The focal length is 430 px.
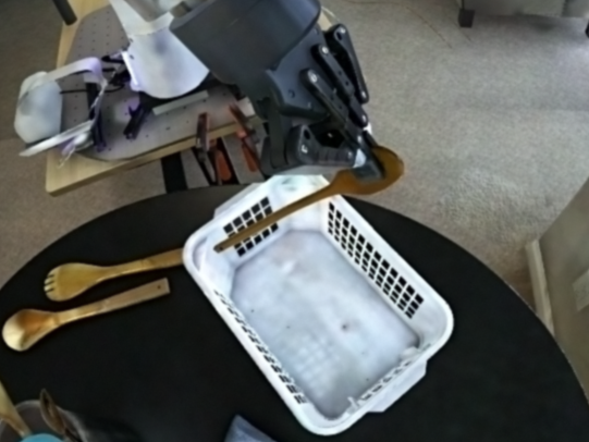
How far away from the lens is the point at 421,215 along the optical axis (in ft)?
4.74

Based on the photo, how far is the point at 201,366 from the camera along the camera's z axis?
0.54 meters

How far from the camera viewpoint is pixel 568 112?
157.8 cm

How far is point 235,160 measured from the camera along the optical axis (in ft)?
5.37

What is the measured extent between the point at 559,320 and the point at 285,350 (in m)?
0.98

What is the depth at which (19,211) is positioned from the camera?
165.2cm

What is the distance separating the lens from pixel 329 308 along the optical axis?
56.3 centimetres

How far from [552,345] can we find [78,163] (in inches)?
34.01

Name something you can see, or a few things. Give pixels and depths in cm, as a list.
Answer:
- brown wooden spoon [340, 187]: 33.4 cm
- wooden fork [63, 287]: 60.4 cm
- white basket [321, 345]: 54.1 cm
- headset [46, 134]: 75.4 cm

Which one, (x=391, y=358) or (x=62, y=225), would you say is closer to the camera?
(x=391, y=358)

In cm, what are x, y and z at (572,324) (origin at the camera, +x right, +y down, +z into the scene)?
(77.2, 29.5, 101.9)

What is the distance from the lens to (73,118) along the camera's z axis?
827mm

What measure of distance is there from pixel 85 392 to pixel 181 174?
1.08 metres

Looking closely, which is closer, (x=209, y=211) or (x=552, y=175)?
(x=209, y=211)

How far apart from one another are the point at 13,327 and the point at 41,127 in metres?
0.39

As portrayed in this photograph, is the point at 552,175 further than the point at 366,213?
Yes

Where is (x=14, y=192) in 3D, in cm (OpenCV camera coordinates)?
(-128.4, -12.1, 170.8)

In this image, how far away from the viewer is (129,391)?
53.5 cm
